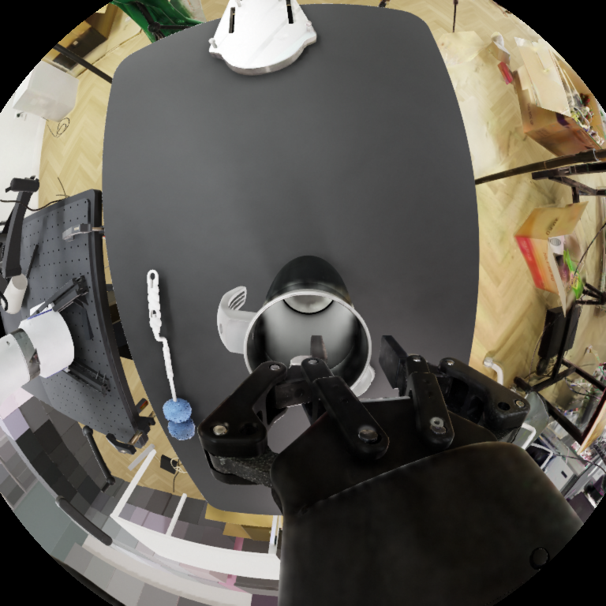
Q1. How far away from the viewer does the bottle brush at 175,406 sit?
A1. 15.7 inches.

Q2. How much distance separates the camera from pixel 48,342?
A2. Close to 12.6 inches.

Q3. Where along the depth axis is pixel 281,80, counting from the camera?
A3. Approximately 11.2 inches.

